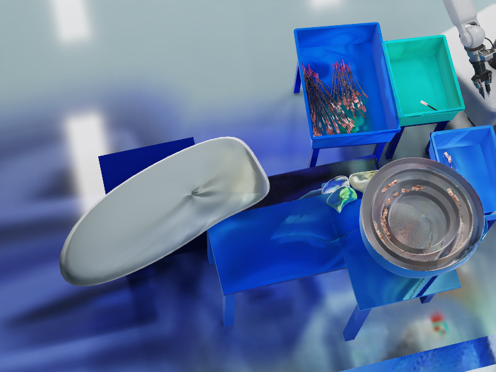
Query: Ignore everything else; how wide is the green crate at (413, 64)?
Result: Around 0.31 meters.
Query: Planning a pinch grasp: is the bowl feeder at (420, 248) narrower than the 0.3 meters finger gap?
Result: Nope.
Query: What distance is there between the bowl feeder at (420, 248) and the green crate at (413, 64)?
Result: Around 1.22 meters.
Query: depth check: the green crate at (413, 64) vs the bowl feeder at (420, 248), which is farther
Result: The green crate.
